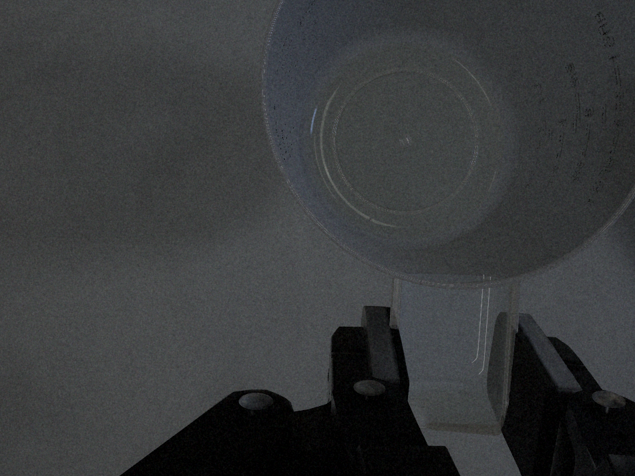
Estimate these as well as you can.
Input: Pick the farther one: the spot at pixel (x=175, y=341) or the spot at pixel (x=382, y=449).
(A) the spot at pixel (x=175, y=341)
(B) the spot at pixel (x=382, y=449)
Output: (A)
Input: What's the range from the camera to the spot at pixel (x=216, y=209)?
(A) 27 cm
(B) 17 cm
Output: (A)
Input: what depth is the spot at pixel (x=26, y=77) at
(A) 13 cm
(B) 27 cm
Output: (B)
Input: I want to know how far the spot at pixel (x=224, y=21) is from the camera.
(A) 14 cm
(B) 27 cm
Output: (B)
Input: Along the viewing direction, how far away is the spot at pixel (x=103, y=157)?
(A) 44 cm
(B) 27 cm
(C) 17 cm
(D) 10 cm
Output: (B)
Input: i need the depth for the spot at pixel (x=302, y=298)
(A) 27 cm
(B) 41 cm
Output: (A)
